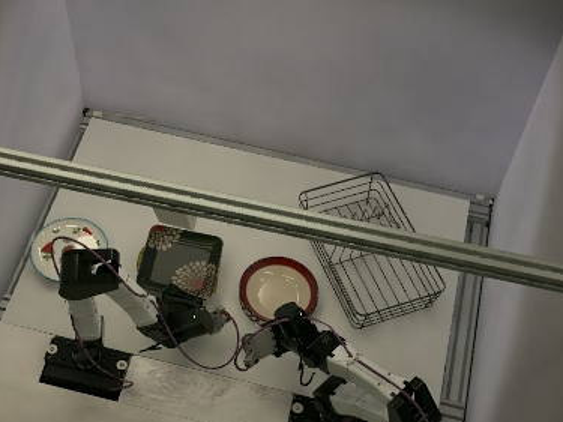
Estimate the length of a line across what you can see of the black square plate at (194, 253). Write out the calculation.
True span ≈ 19.3 cm
Opposite edges: (142, 255), (217, 269)
Span in the image = √((217 - 142)² + (269 - 255)²) = 76 px
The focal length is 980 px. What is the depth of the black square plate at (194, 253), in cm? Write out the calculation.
Depth = focal length × true span / span in the image = 980 × 19.3 / 76 = 248.9 cm
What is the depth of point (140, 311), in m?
2.164
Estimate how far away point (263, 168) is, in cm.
276.3
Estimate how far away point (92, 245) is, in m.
2.561
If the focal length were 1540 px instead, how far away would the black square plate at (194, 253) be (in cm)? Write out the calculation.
Depth = focal length × true span / span in the image = 1540 × 19.3 / 76 = 391.1 cm
